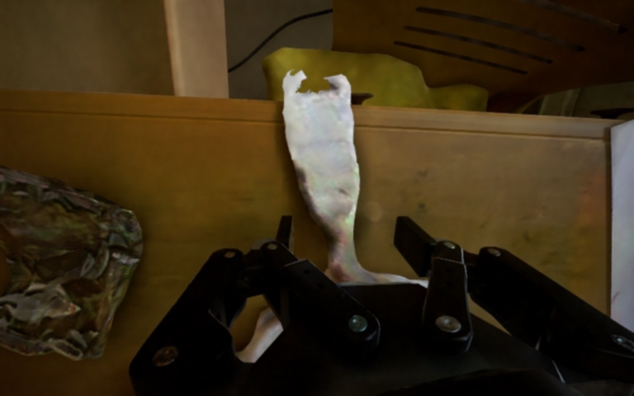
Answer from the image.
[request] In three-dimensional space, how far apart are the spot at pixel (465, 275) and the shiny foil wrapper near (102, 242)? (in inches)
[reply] around 8.7in
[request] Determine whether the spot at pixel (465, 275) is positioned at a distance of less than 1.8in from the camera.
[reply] no
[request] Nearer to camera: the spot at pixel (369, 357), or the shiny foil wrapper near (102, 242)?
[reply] the spot at pixel (369, 357)
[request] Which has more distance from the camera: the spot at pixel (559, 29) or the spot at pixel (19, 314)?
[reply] the spot at pixel (559, 29)
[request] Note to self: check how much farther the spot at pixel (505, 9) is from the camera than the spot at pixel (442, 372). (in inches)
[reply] around 8.0in
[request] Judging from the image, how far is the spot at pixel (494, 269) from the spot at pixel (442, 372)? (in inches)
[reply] around 2.7in
